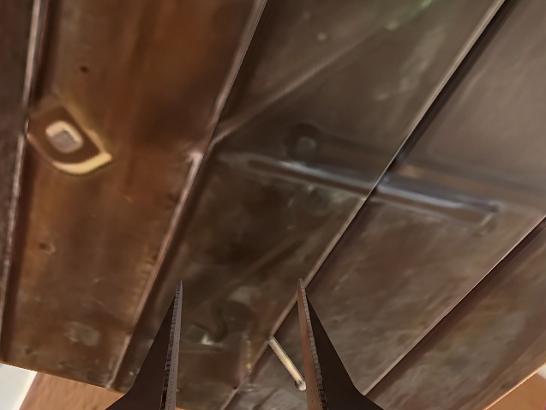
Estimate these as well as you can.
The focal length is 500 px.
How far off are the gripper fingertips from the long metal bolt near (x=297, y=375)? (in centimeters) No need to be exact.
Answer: 22
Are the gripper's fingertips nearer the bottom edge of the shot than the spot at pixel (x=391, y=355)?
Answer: No
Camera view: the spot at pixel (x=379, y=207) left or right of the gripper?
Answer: right
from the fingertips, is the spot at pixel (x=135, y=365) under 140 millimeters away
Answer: No
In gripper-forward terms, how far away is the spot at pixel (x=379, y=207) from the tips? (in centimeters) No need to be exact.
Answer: 10
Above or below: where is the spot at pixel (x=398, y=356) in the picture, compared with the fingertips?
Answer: Below
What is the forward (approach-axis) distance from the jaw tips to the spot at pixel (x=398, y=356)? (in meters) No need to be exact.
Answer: 0.09
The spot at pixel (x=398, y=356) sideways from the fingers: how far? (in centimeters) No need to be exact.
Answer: right by 10
